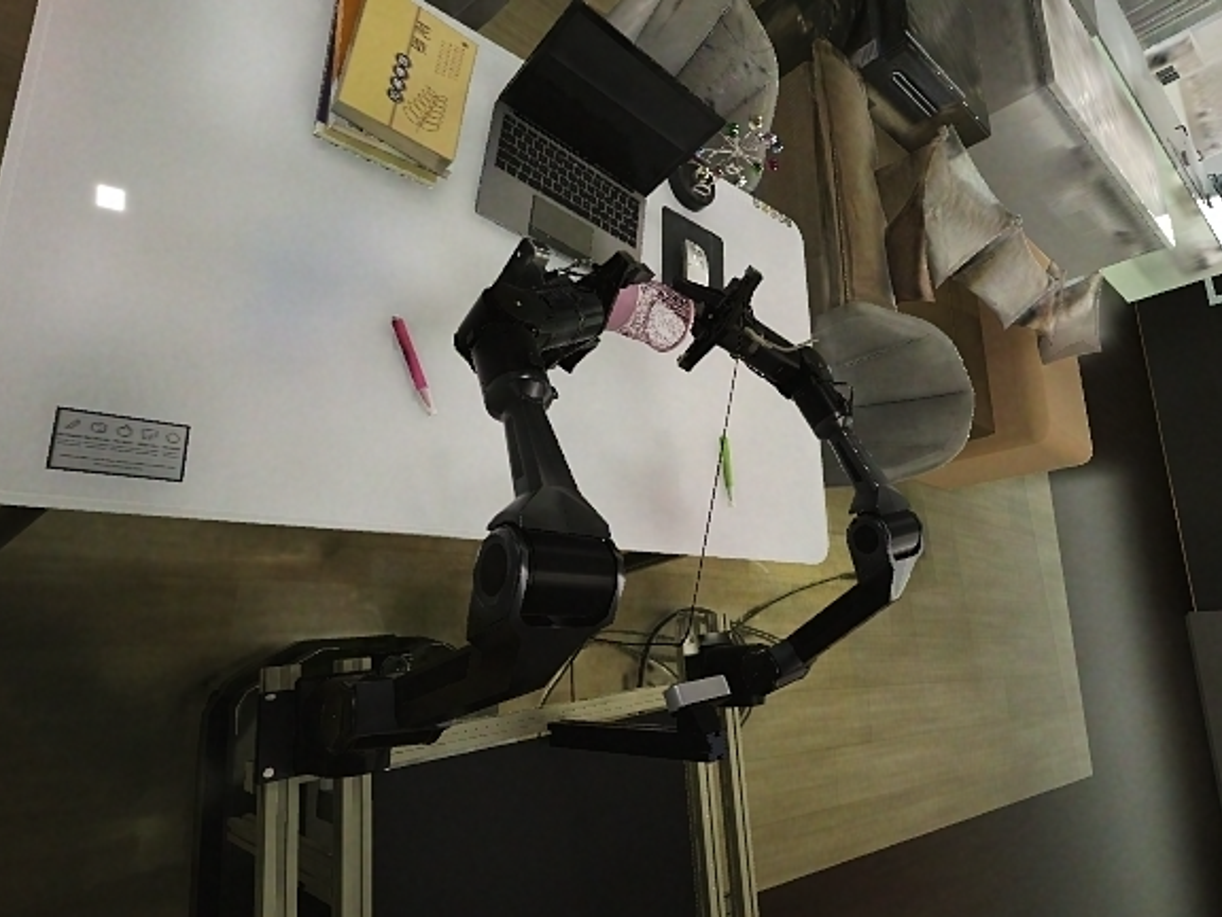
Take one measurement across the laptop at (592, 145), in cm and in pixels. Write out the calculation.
Actual size: about 28.8 cm
Endpoints: (503, 90), (657, 186)
Size in pixels = sqrt((657 - 503)^2 + (186 - 90)^2) = 181 px
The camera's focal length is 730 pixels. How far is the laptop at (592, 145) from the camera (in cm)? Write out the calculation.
Depth = focal length * actual size / size in pixels = 730 * 28.8 / 181 = 116.2 cm
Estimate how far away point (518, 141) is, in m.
1.094
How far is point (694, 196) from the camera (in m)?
1.344
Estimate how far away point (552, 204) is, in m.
1.116
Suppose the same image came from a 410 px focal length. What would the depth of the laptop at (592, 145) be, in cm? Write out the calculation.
Depth = focal length * actual size / size in pixels = 410 * 28.8 / 181 = 65.2 cm
